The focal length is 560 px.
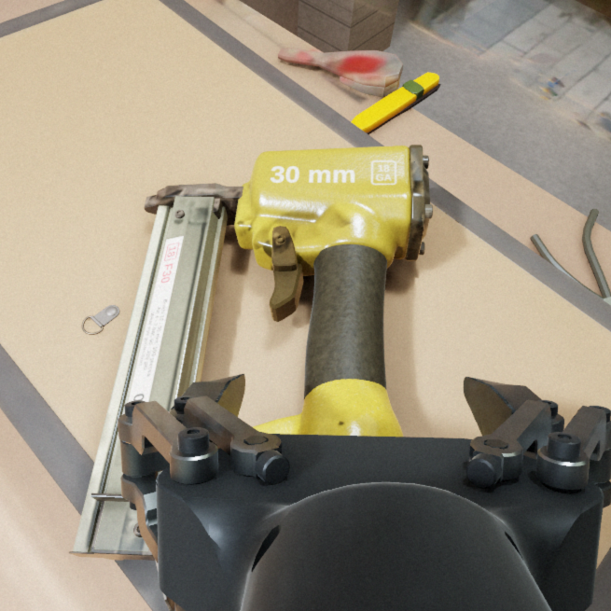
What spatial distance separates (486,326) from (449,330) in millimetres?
24

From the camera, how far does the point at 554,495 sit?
112 millimetres

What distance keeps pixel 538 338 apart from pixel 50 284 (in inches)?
11.39

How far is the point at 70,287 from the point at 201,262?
0.279 feet

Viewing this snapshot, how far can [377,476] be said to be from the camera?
0.12m

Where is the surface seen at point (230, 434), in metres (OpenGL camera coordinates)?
(-0.017, -0.029, -0.127)

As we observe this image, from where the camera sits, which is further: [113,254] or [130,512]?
[113,254]

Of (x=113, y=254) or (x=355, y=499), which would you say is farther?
(x=113, y=254)

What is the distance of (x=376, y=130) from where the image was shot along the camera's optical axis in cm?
55.5

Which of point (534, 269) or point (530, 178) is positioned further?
point (530, 178)

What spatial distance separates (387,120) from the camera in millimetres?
558

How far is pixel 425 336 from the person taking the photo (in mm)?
328

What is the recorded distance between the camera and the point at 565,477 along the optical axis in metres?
0.11

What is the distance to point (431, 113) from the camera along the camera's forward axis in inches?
78.92

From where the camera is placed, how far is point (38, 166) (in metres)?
0.38

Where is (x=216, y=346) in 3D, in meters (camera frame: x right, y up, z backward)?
(-0.050, -0.023, -0.317)

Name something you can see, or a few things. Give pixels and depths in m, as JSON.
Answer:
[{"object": "yellow cutter", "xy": [393, 107], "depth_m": 0.556}, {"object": "yellow black nail gun", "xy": [363, 199], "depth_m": 0.309}]

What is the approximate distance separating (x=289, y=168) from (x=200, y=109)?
0.14 m
